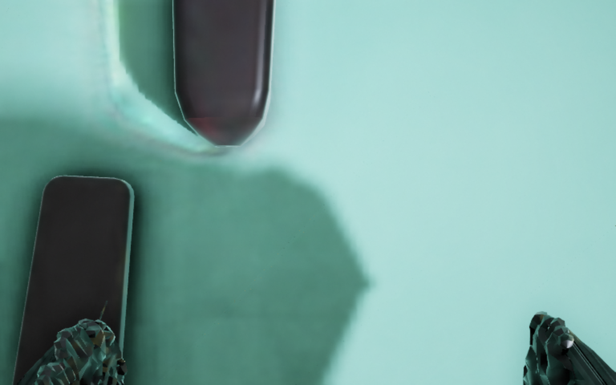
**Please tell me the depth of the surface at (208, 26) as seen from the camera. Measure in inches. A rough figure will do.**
5 inches.

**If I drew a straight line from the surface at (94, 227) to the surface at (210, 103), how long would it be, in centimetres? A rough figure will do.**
3 centimetres.

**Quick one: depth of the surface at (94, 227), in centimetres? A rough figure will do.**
12 centimetres.

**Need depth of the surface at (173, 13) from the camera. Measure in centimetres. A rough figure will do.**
12 centimetres.

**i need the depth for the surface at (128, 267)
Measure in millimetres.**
125 millimetres.

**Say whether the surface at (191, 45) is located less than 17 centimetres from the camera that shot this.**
Yes.

